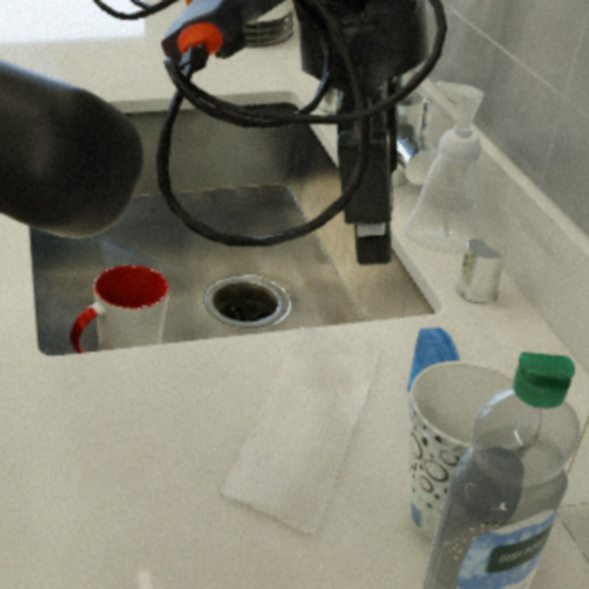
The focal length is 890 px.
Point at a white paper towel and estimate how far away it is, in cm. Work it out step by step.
Location: (313, 369)
Edge pixels: (262, 403), (348, 441)
Size in pixels = √((348 − 262)² + (441 − 403)²) = 94 px
Real size ≈ 8.3 cm
Depth = focal length × real size ÷ size in pixels = 890 × 8.3 ÷ 94 = 78.6 cm
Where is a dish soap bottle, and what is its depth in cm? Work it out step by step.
Location: (482, 514)
Edge pixels: (448, 481), (558, 511)
Size in pixels = √((558 − 448)² + (511 − 481)²) = 114 px
Real size ≈ 6.7 cm
Depth = focal length × real size ÷ size in pixels = 890 × 6.7 ÷ 114 = 52.3 cm
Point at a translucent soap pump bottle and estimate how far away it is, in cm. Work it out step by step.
Location: (448, 194)
Edge pixels: (418, 199), (475, 210)
Size in pixels = √((475 − 418)² + (210 − 199)²) = 58 px
Real size ≈ 6.2 cm
Depth = focal length × real size ÷ size in pixels = 890 × 6.2 ÷ 58 = 95.1 cm
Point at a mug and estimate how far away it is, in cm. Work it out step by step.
Location: (130, 288)
Edge pixels: (84, 309), (167, 309)
Size in pixels = 167 − 84 = 83 px
Real size ≈ 9.4 cm
Depth = focal length × real size ÷ size in pixels = 890 × 9.4 ÷ 83 = 100.8 cm
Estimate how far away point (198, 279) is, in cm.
124.8
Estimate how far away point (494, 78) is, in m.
0.980
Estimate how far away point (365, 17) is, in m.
0.485
